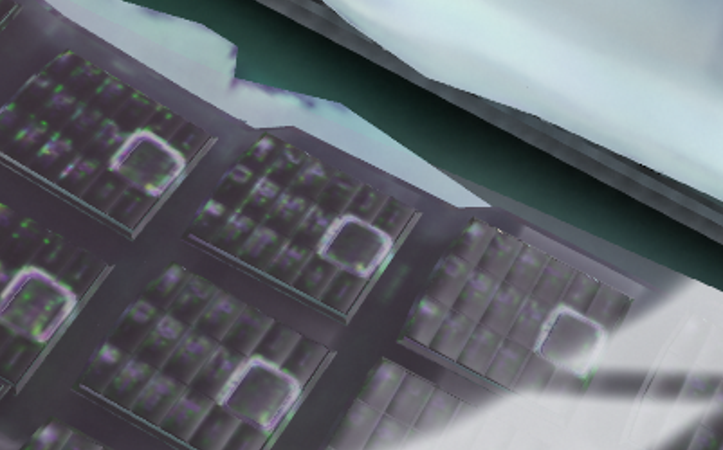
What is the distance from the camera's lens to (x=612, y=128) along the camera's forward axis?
2.406ft

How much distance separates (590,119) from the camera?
0.734 metres

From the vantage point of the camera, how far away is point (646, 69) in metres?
0.761

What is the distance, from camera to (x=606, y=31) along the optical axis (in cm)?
76.9

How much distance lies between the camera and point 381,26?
2.424 ft

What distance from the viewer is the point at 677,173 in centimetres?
72.5

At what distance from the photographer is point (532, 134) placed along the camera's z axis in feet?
2.515

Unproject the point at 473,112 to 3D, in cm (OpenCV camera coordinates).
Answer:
(3.6, -3.6, 76.6)

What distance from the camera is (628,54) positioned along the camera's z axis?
764mm

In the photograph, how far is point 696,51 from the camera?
77.5cm
